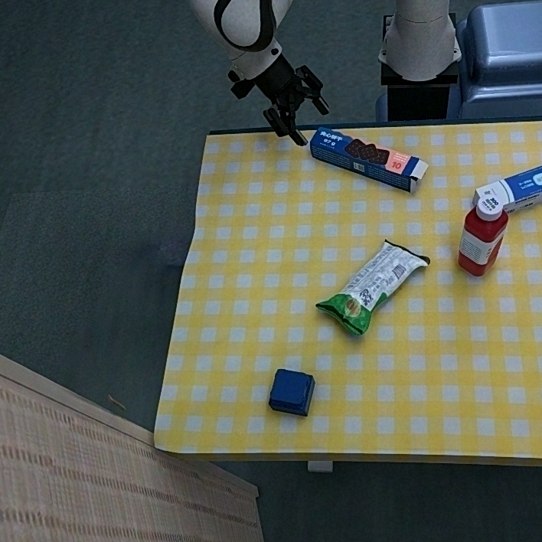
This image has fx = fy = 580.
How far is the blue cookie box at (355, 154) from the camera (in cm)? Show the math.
Real size ~ 25.0 cm
Edges: (310, 139), (421, 177)
Apparent size = sqrt((421 - 310)**2 + (177 - 139)**2) = 117 px
Depth = focal length * real size / apparent size = 580 * 25.0 / 117 = 123.9 cm
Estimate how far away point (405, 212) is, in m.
1.16
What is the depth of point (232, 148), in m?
1.28
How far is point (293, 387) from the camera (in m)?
0.96
